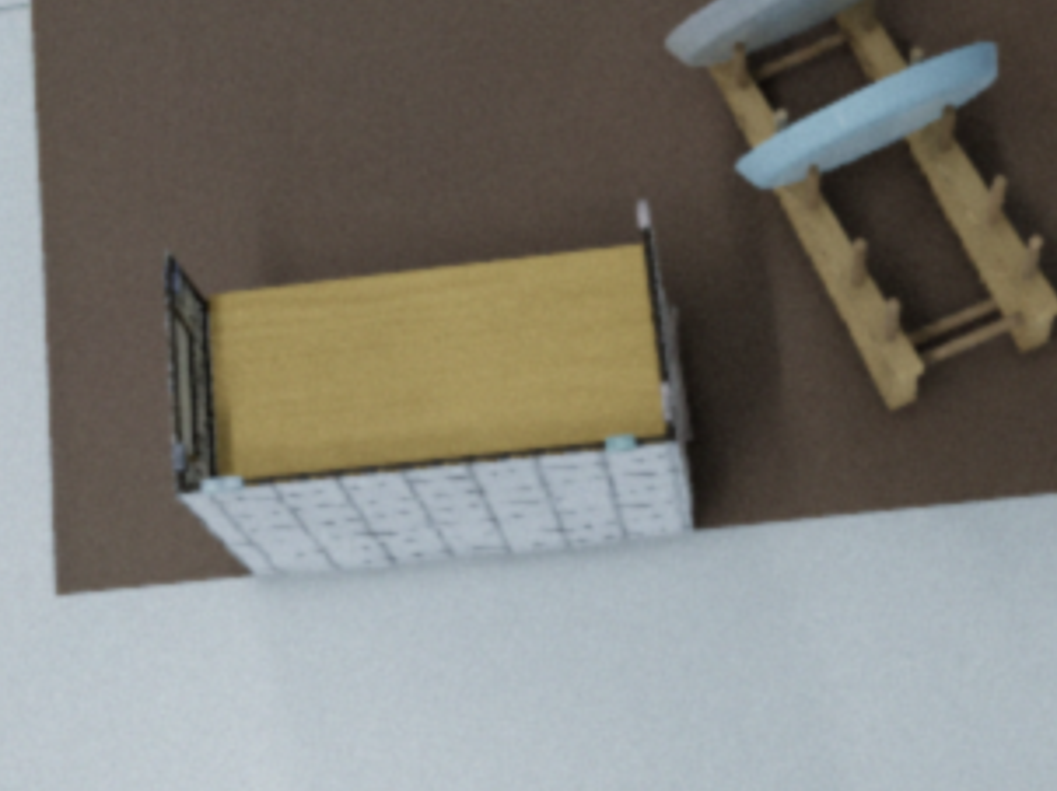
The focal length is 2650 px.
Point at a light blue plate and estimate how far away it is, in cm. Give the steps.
Location: (855, 131)
Opposite edges: (749, 179), (997, 55)
Apparent size = √((997 - 749)² + (179 - 55)²) = 277 px
Actual size ≈ 17.6 cm
Distance from the camera = focal length × actual size / apparent size = 2650 × 17.6 / 277 = 168.4 cm
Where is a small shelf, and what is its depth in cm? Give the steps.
Location: (474, 442)
Opposite edges: (171, 419), (678, 366)
Apparent size = √((678 - 171)² + (419 - 366)²) = 510 px
Actual size ≈ 32.7 cm
Distance from the camera = focal length × actual size / apparent size = 2650 × 32.7 / 510 = 169.9 cm
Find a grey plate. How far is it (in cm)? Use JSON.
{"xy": [775, 12], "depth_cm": 177.4}
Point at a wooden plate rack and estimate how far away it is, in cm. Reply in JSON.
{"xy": [974, 204], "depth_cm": 177.7}
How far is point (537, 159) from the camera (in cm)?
193.7
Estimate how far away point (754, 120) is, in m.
1.865
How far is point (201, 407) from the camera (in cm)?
175.6
